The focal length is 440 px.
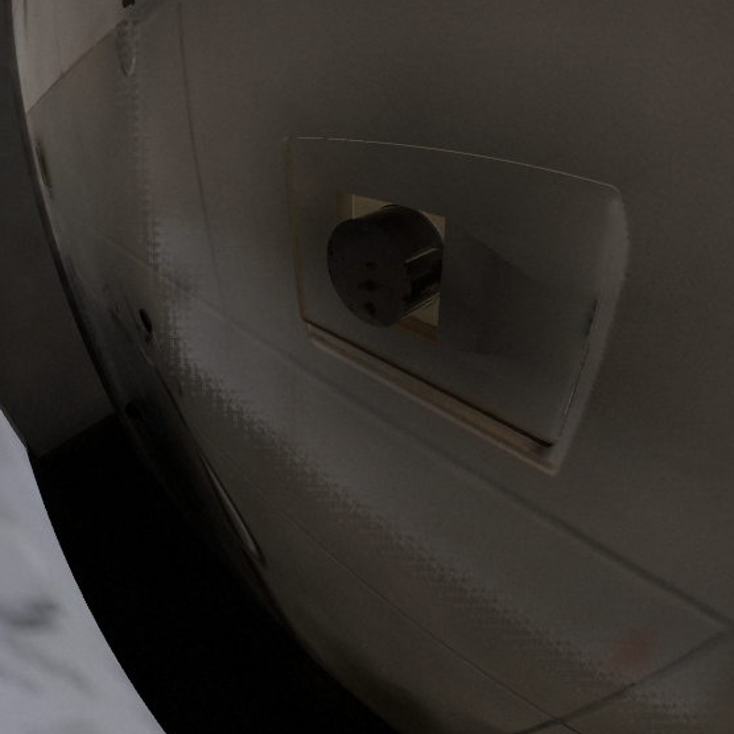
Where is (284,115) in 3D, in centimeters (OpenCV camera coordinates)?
(-3.1, -9.4, 14.3)

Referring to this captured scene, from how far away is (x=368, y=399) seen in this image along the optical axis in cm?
19.1

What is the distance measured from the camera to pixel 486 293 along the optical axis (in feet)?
0.40

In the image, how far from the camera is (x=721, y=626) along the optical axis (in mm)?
100

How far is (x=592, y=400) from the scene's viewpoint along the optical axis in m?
0.11

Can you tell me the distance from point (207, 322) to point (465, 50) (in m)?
0.25

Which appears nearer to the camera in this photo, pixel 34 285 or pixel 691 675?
pixel 691 675

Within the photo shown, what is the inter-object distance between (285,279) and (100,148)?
0.947 feet

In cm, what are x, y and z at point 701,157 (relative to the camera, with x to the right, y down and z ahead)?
(6.9, -4.3, 6.4)

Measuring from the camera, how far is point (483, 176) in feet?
0.34

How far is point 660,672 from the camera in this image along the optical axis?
130 mm

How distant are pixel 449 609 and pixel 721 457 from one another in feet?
0.66

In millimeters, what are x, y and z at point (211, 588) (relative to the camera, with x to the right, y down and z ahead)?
(-431, 612, 1050)

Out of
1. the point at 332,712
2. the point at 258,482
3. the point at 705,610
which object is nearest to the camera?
the point at 705,610

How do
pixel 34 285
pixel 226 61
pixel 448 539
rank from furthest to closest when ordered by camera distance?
pixel 34 285 > pixel 448 539 > pixel 226 61

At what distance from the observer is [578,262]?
0.10 meters

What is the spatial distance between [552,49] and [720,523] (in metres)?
0.13

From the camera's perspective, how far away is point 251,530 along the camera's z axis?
1.722ft

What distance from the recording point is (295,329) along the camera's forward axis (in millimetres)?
208

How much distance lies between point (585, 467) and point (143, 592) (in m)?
1.29

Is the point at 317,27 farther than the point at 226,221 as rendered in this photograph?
No

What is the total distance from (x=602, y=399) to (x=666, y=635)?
113 mm

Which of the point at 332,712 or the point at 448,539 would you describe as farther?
the point at 332,712
